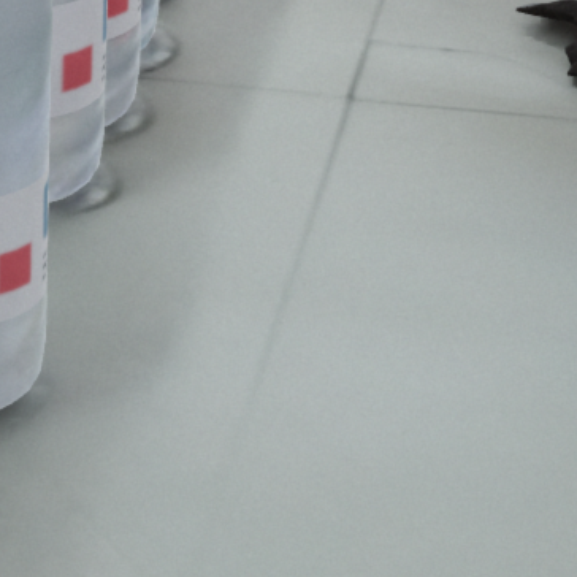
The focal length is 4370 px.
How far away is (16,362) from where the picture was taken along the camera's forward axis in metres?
2.14

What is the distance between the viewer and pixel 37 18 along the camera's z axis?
6.769 feet

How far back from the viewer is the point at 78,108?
233.4 centimetres

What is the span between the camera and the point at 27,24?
6.751ft

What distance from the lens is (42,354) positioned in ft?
7.09
